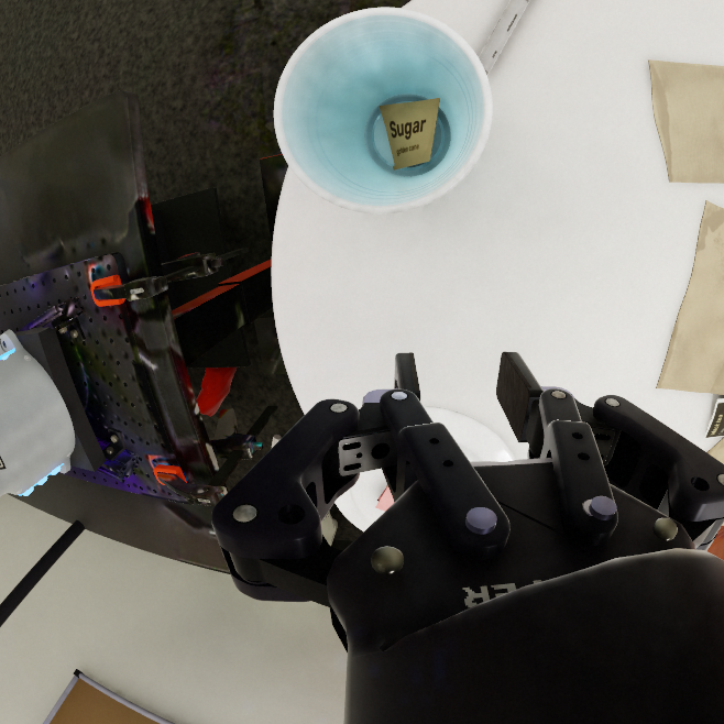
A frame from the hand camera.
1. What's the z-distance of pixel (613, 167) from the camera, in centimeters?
approximately 22.9 centimetres
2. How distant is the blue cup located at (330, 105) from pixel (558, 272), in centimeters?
approximately 19.5 centimetres
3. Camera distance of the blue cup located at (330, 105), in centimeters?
approximately 19.6 centimetres
